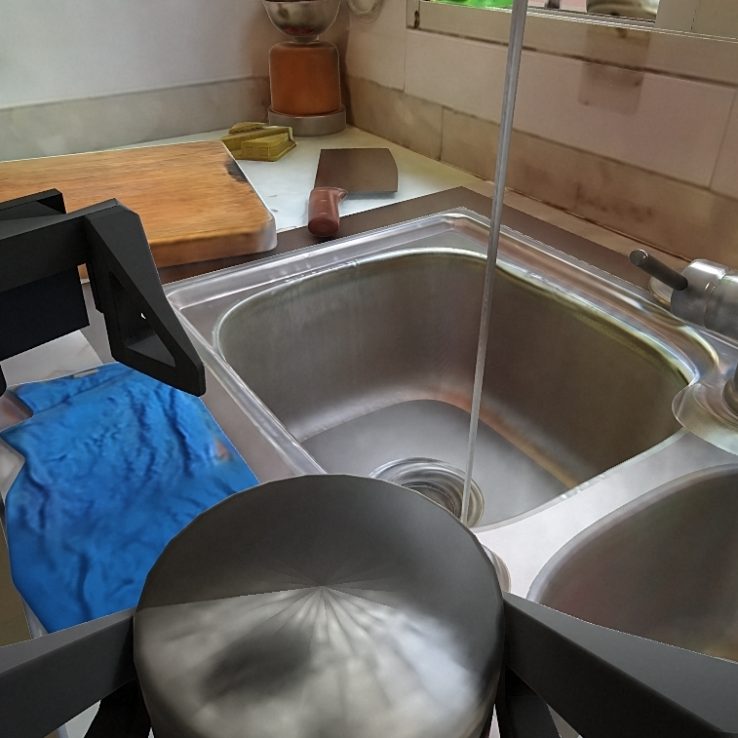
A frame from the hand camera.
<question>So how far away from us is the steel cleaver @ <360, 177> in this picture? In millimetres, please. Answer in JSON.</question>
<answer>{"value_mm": 796}</answer>
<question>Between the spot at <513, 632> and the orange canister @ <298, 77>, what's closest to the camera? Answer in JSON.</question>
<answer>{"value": "spot at <513, 632>"}</answer>
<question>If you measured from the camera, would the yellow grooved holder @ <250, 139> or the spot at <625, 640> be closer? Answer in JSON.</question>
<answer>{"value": "spot at <625, 640>"}</answer>
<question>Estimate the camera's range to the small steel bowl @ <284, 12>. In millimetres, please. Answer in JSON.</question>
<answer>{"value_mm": 898}</answer>
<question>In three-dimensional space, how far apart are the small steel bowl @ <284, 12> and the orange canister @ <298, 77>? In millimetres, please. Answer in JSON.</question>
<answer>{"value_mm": 81}</answer>
